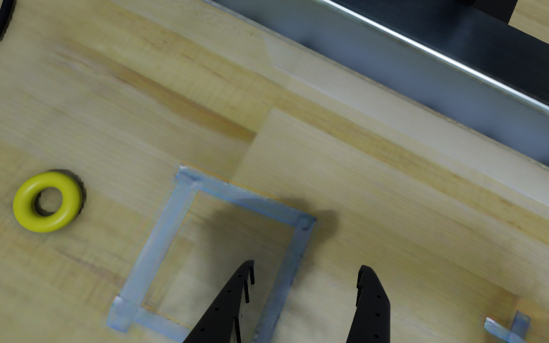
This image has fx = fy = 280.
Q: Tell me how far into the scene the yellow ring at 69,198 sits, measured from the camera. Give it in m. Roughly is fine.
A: 0.18 m
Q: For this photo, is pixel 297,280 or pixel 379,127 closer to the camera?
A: Pixel 297,280
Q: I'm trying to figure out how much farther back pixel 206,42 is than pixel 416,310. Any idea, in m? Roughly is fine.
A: 0.03 m
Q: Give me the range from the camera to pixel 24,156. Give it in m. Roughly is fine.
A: 0.19 m
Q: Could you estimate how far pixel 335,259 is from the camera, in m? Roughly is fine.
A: 0.20 m
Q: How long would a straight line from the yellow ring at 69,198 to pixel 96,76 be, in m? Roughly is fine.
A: 0.09 m
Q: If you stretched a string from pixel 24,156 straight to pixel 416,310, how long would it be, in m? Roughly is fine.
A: 0.29 m
